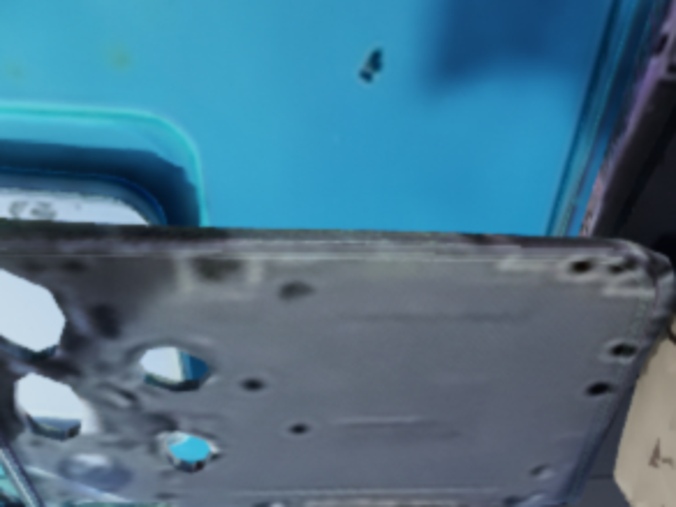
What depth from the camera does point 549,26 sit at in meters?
0.107

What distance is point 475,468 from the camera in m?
0.082

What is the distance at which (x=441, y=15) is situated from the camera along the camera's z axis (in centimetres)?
10.7

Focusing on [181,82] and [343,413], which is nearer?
[343,413]

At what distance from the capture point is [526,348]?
0.068m

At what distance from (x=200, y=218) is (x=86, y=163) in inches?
0.86

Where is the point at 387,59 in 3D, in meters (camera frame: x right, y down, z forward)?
(0.008, -0.029, 0.111)

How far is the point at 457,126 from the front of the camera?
0.385 feet

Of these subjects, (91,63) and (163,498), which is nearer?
(163,498)

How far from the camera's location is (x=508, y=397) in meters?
0.073

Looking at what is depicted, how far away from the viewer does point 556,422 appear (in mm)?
76

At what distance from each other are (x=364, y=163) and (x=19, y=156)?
0.061 metres

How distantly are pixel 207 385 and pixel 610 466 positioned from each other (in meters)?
0.108

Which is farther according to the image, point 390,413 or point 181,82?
point 181,82

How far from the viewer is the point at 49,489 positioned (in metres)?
0.082

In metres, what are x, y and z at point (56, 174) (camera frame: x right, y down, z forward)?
(-0.049, -0.013, 0.121)
